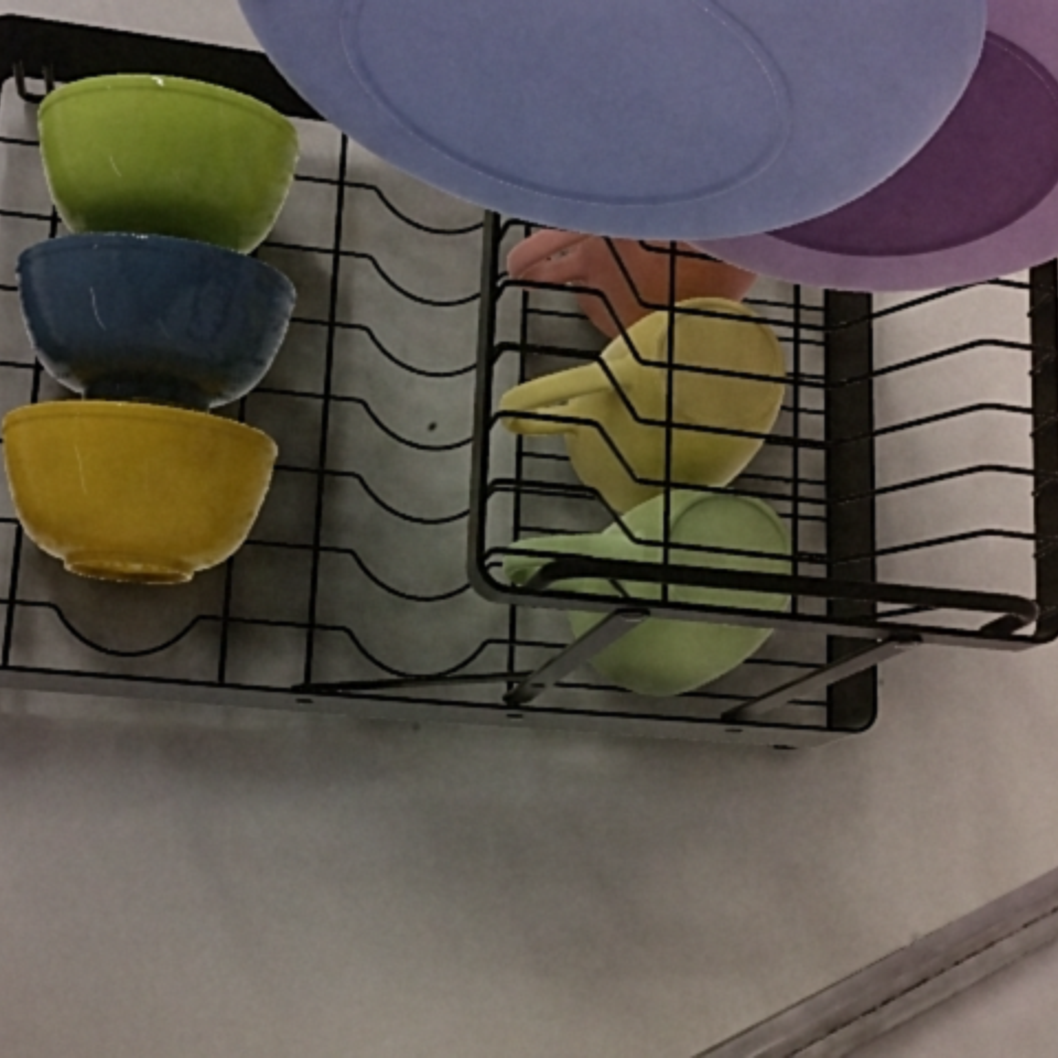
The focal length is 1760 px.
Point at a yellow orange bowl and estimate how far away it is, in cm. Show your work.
Position in the image: (144, 521)
Edge pixels: (9, 483), (262, 501)
Span in pixels = sqrt((262 - 9)**2 + (501 - 483)**2) = 254 px
Real span ~ 10.0 cm
Distance = focal length * real span / span in pixels = 1760 * 10.0 / 254 = 69.3 cm
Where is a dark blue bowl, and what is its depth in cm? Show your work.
Position in the image: (175, 351)
Edge pixels: (19, 306), (284, 335)
Span in pixels = sqrt((284 - 19)**2 + (335 - 306)**2) = 267 px
Real span ~ 10.7 cm
Distance = focal length * real span / span in pixels = 1760 * 10.7 / 267 = 70.5 cm
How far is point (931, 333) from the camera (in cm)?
88.9
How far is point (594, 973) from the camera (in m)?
0.78
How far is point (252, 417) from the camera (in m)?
0.81
